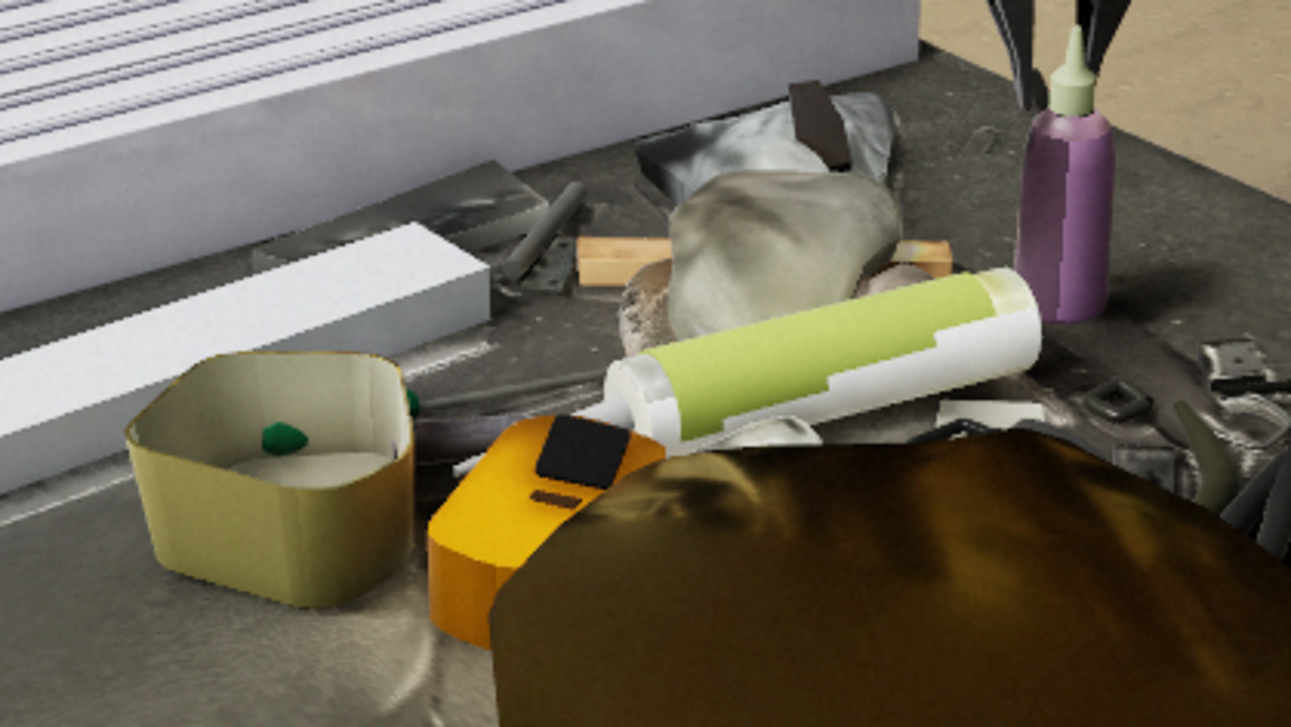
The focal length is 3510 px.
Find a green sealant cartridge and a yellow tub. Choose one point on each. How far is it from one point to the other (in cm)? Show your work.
Green sealant cartridge: pixel (710, 398), depth ~ 159.3 cm
Yellow tub: pixel (325, 537), depth ~ 148.6 cm
Gap across the image ~ 18.0 cm
Depth gap = 159.3 - 148.6 = 10.7 cm
Straight-line distance = sqrt(gap across the image**2 + depth gap**2) = sqrt(18.0**2 + 10.7**2) = 20.9 cm
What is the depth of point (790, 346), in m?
1.61
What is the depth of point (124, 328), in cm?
169.1
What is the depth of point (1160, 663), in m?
1.33
